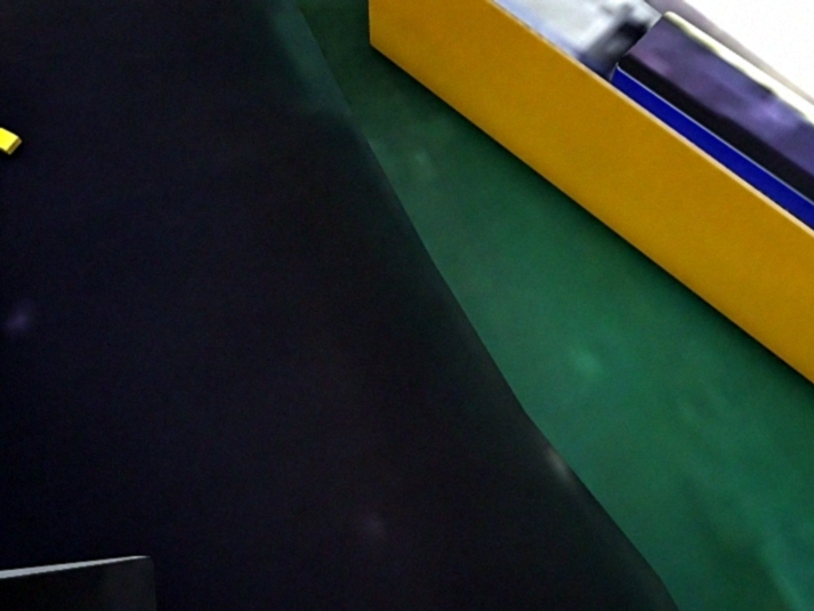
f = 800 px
1. For alignment with pixel (89,57), what lateral step should the arm take?
left: 11.0 cm
2. Tell me the distance from the viewpoint to pixel (89,57).
approximately 23.5 cm
3. In your own frame, how far and which ways do you need to move to touch pixel (609,386)?
right: 3.8 cm, then up: 1.2 cm, then forward: 9.2 cm
